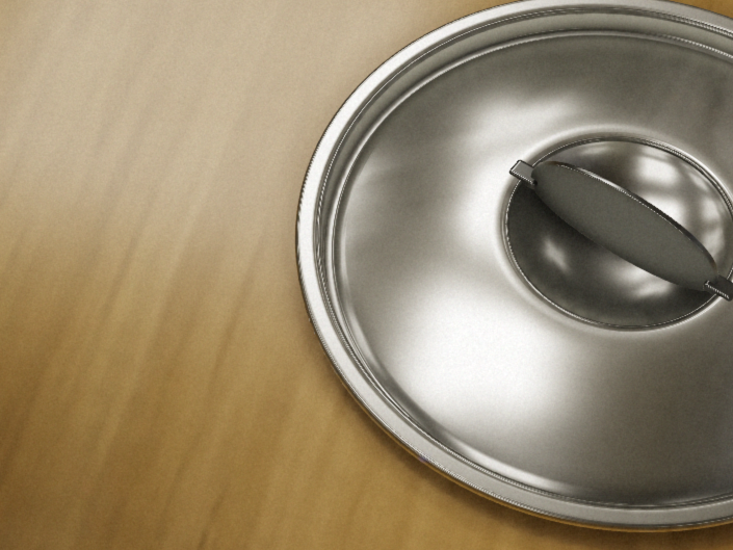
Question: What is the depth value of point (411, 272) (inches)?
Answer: 17 inches

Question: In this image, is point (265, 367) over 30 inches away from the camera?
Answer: No

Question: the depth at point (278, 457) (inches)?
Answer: 16 inches

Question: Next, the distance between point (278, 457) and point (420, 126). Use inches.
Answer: 3 inches

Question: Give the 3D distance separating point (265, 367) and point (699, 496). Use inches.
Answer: 3 inches

